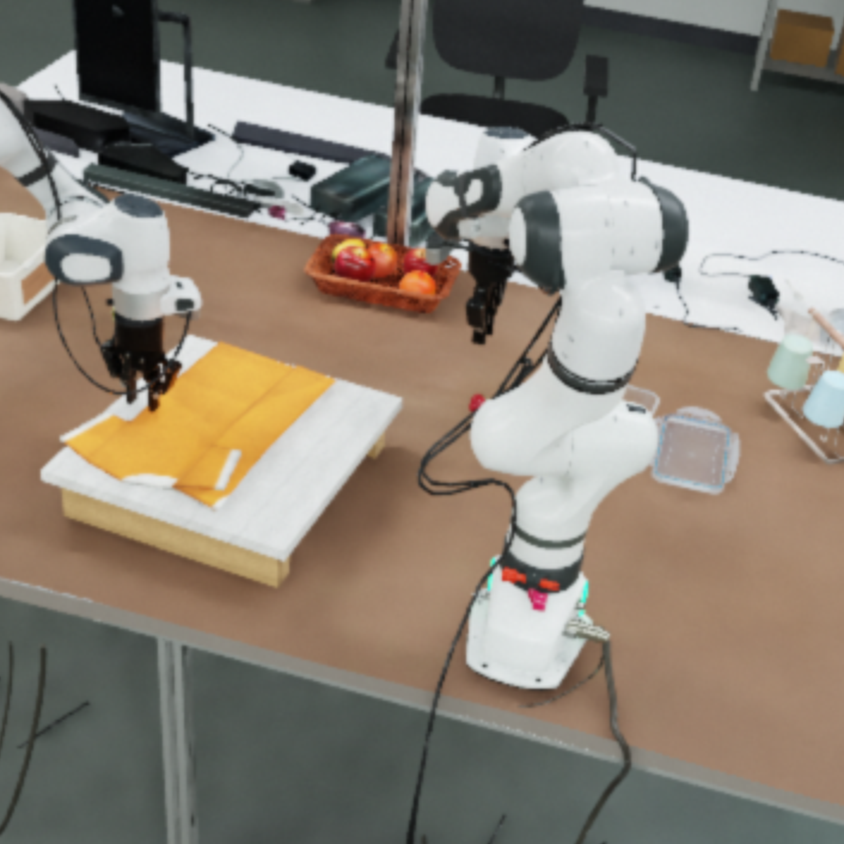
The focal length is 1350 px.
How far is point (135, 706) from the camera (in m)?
2.764
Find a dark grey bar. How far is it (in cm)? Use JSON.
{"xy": [304, 147], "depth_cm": 328.4}
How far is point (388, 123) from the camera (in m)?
3.493
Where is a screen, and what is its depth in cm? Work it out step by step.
Pixel: (113, 3)
Edge pixels: (76, 65), (190, 42)
Apparent size = sqrt((190 - 76)^2 + (65 - 42)^2) = 116 px
Real size: about 28.8 cm
Depth = focal length * real size / apparent size = 1350 * 28.8 / 116 = 335.2 cm
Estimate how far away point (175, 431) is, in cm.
216.4
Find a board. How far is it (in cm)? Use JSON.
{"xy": [280, 500], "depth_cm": 205.9}
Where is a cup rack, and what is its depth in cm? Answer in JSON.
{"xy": [842, 343], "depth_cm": 246.3}
